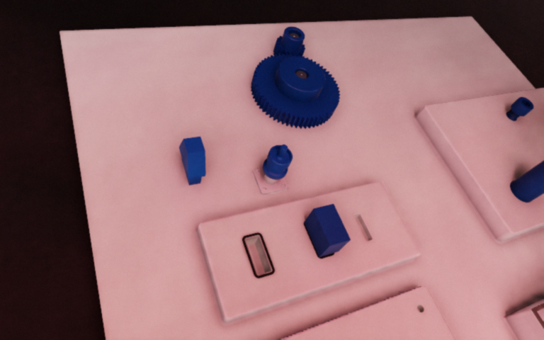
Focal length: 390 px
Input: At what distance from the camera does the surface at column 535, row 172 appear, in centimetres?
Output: approximately 24.1 centimeters
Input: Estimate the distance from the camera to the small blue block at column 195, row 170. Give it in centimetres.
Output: approximately 20.6 centimeters
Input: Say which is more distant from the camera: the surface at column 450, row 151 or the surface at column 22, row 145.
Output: the surface at column 450, row 151
